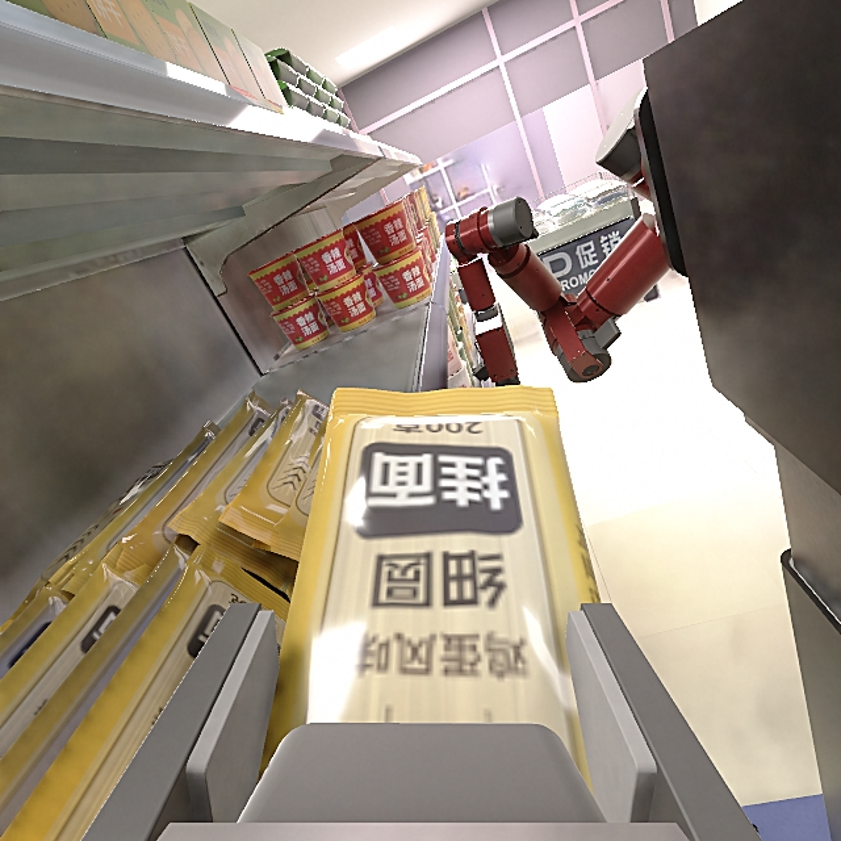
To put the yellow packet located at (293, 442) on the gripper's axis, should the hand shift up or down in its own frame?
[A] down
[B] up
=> [A] down
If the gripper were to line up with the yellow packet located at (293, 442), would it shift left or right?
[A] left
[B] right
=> [A] left
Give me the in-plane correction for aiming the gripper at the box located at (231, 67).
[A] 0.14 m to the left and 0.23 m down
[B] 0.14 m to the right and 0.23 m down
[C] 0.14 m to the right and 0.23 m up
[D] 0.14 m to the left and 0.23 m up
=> [D] 0.14 m to the left and 0.23 m up
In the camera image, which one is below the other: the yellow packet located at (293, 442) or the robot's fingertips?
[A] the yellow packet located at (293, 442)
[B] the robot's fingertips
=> [B] the robot's fingertips
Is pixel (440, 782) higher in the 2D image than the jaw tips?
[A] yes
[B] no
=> [B] no
